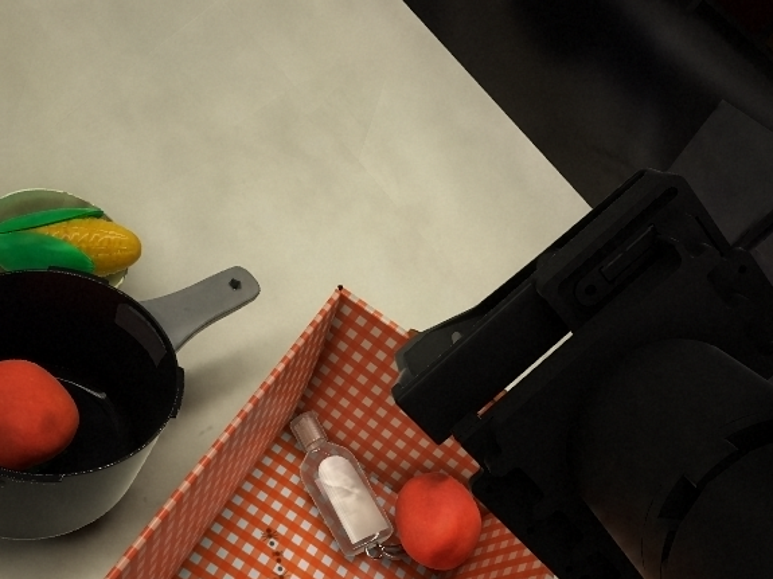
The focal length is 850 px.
Q1. Please tell me the depth of the small clear bottle seen at column 340, row 491 as seen from the camera. Use a full sentence.
A1. The depth at the small clear bottle seen at column 340, row 491 is 49.3 centimetres.

Q2. What distance separates the red plush fruit seen at column 436, row 528 from the camera? Use a full sentence.
A2. The camera sees the red plush fruit seen at column 436, row 528 at a depth of 46.7 centimetres.

Q3. What would you say the width of the red plush fruit seen at column 436, row 528 is? Use a full sentence.
A3. The red plush fruit seen at column 436, row 528 measures 5.0 centimetres across.

